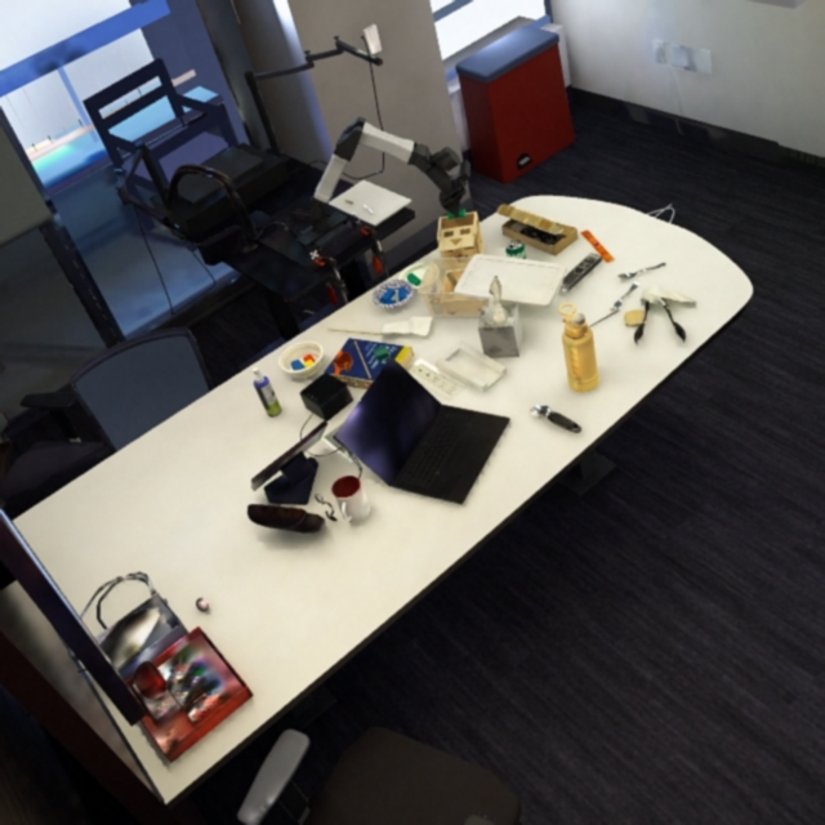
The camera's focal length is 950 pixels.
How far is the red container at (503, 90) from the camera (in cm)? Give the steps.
True span: about 70.7 cm
Opposite edges: (504, 36), (529, 170)
Span in the image = sqrt((529 - 504)^2 + (170 - 36)^2) = 136 px
Depth = focal length * true span / span in the image = 950 * 70.7 / 136 = 493.9 cm
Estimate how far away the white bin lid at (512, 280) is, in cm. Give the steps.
True span: about 33.8 cm
Opposite edges: (462, 274), (560, 287)
Span in the image = sqrt((560 - 462)^2 + (287 - 274)^2) = 99 px
Depth = focal length * true span / span in the image = 950 * 33.8 / 99 = 324.3 cm
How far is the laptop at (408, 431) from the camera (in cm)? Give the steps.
True span: about 40.3 cm
Opposite edges: (357, 404), (481, 469)
Span in the image = sqrt((481 - 357)^2 + (469 - 404)^2) = 140 px
Depth = focal length * true span / span in the image = 950 * 40.3 / 140 = 273.5 cm
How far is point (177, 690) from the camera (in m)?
2.360
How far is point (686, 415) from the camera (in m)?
3.670
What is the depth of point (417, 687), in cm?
309.0
